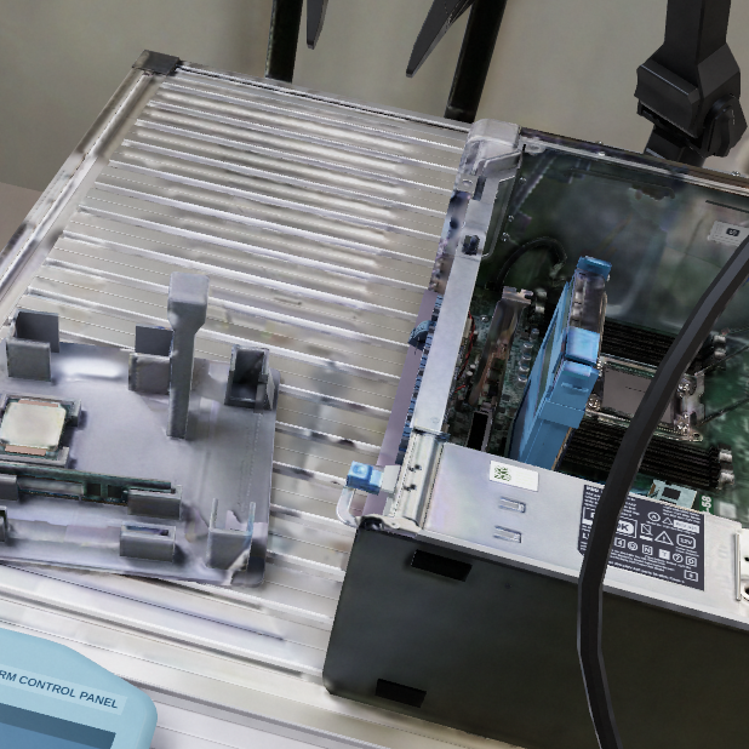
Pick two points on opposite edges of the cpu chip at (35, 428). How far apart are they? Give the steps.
Real size ~ 4.4 cm
Edges: (0, 425), (62, 432)
Size in pixels = sqrt((62 - 0)**2 + (432 - 425)**2) = 62 px
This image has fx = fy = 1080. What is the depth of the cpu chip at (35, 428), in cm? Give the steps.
Depth = focal length * real size / size in pixels = 1080 * 4.4 / 62 = 76.6 cm
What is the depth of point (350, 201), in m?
1.034
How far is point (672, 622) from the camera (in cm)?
54.0
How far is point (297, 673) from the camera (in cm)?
68.4
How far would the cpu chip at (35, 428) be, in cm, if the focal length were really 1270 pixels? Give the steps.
Depth = focal length * real size / size in pixels = 1270 * 4.4 / 62 = 90.1 cm
